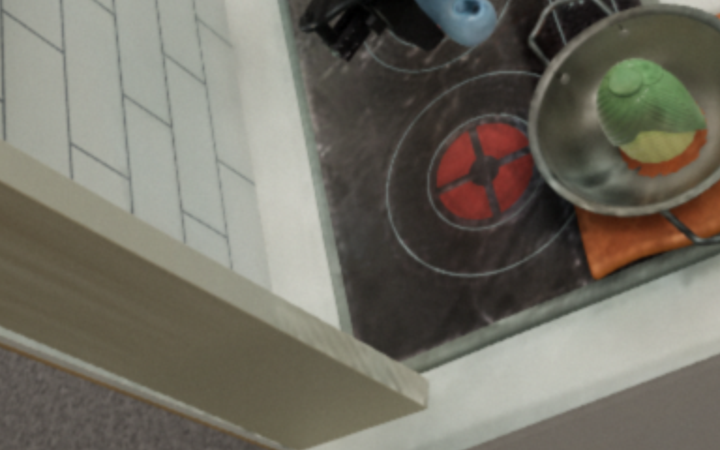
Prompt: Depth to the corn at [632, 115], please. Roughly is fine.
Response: 18 inches

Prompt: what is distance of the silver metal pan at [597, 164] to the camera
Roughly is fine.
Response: 20 inches

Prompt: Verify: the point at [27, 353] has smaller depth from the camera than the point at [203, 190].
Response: Yep

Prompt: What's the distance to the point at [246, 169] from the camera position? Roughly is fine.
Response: 25 inches

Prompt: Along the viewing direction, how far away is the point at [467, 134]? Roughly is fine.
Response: 22 inches

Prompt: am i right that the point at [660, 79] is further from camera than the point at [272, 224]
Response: Nope

